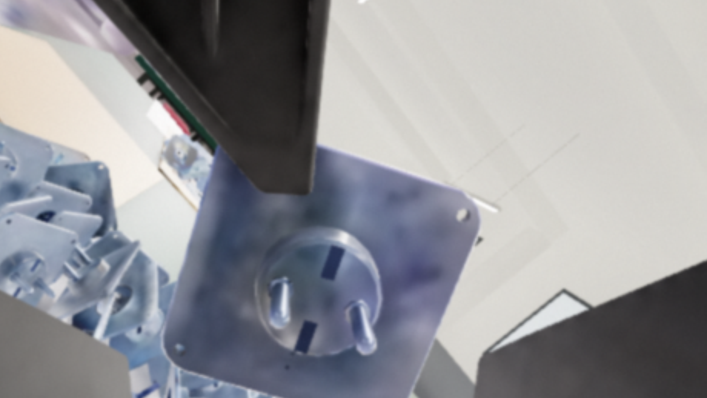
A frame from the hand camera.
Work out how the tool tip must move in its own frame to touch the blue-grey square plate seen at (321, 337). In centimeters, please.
0.6 cm right, 1.6 cm down, 3.9 cm forward.
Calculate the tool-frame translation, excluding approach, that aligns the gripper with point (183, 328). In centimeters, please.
2.8 cm left, 1.9 cm down.
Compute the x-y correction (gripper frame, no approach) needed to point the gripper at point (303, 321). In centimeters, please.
0.1 cm right, 1.2 cm down.
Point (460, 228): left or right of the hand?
Right.
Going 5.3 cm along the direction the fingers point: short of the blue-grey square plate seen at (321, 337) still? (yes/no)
No.
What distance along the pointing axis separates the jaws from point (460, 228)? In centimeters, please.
5.0 cm.
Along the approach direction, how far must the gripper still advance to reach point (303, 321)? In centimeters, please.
3.9 cm.
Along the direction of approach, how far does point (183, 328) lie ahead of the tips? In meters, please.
0.048 m.
